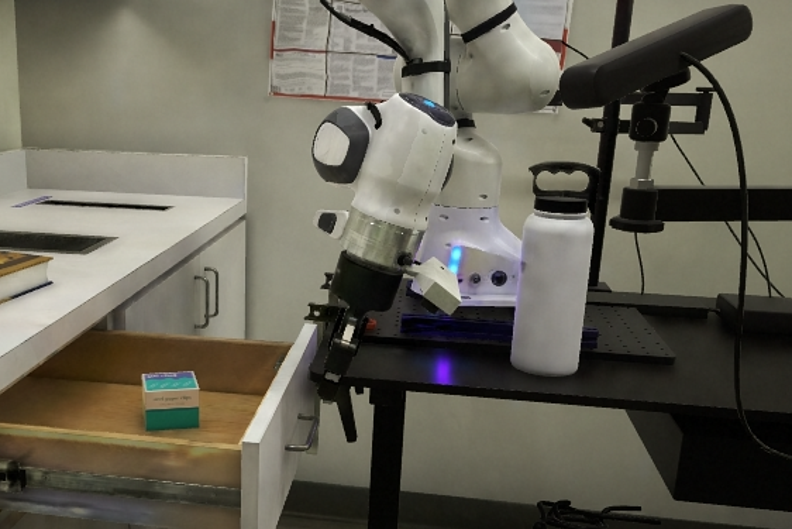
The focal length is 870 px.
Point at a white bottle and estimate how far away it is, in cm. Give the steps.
Location: (557, 346)
Opposite edges: (543, 375), (560, 213)
Size in the image = √((560 - 543)² + (375 - 213)²) = 163 px
Physical size ≈ 21.6 cm
Depth = focal length × physical size / size in the image = 870 × 21.6 / 163 = 115.3 cm
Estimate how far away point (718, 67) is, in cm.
193.9
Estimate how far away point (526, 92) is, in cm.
122.2
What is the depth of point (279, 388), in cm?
103.7
